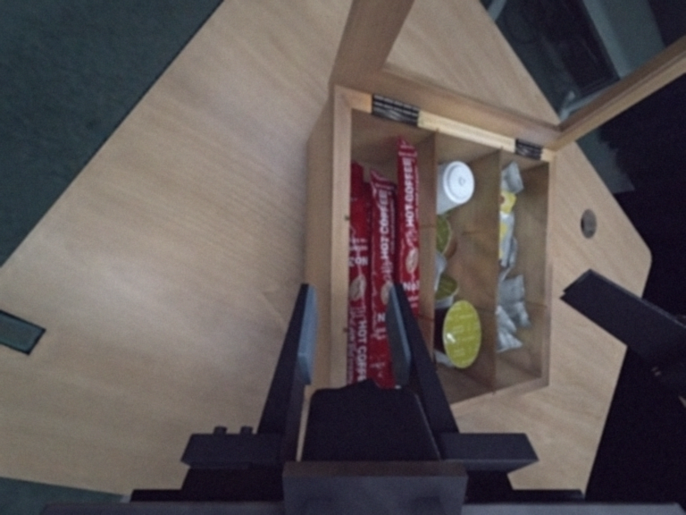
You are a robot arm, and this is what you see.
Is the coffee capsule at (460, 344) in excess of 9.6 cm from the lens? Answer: yes
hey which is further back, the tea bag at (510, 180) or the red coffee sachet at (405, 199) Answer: the tea bag
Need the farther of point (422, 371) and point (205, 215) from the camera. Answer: point (205, 215)
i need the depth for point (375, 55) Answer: 12.6 cm
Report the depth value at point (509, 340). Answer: 23.0 cm
